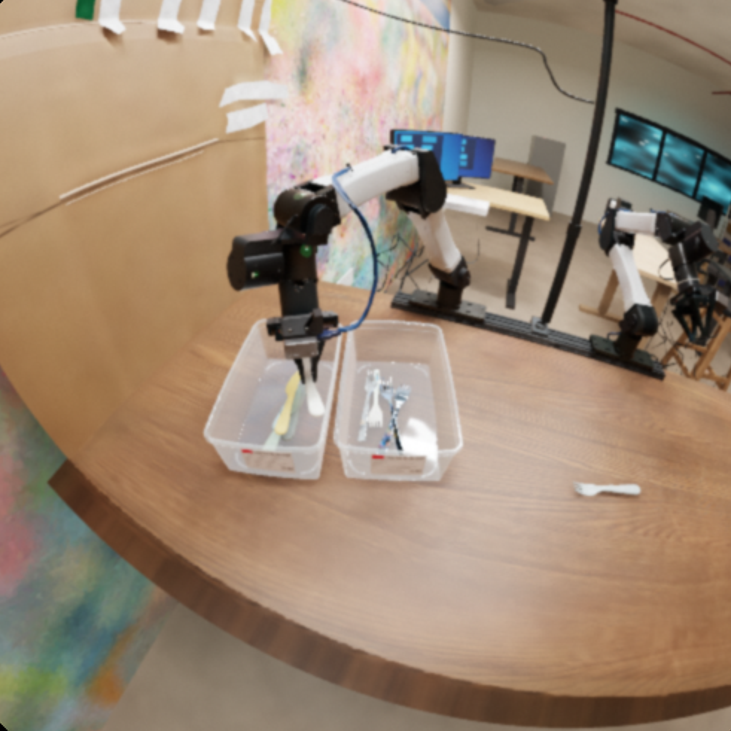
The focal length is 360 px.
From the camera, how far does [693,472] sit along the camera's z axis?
0.510 meters

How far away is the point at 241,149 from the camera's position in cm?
74.7

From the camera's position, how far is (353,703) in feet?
2.402

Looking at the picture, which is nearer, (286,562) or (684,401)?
(286,562)

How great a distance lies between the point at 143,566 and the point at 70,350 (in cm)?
39.3

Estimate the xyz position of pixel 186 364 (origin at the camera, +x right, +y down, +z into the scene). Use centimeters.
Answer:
(-40.9, -0.3, 74.3)

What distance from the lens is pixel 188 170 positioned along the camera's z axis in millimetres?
621

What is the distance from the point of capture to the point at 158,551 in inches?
16.60

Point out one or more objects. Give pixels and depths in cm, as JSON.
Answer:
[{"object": "clear plastic container", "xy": [411, 356], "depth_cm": 74.9}, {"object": "yellow knife", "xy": [282, 420], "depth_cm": 59.6}]

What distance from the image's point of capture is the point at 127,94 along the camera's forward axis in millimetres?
401

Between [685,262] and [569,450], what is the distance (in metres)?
0.471

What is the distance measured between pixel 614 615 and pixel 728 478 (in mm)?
503

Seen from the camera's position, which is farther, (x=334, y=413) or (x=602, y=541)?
(x=334, y=413)

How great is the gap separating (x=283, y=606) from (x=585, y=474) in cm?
54.5

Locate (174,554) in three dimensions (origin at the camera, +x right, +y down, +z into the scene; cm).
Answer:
(-28.3, 28.0, 42.3)

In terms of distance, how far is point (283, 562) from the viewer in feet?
1.429

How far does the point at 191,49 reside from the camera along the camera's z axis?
46.8 cm
